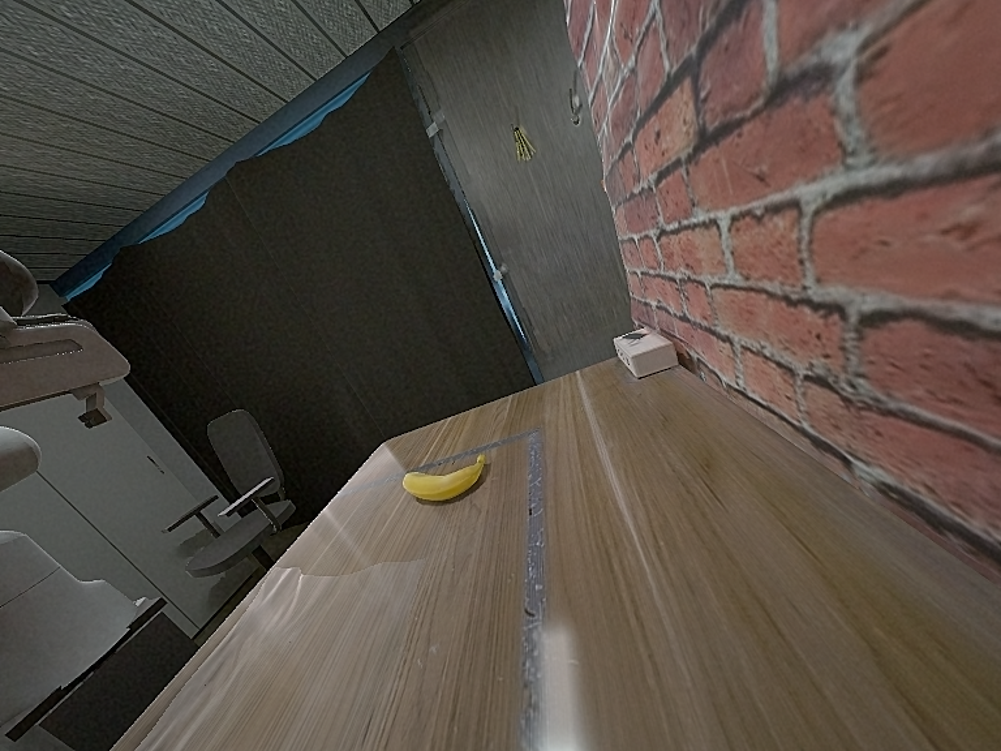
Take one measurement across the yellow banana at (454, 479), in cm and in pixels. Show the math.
True size ≈ 12.1 cm
Endpoints: (408, 491), (480, 473)
Size in the image = √((480 − 408)² + (491 − 473)²) = 74 px
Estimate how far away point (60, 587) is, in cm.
45.8
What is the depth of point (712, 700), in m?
0.169
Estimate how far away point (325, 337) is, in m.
1.998
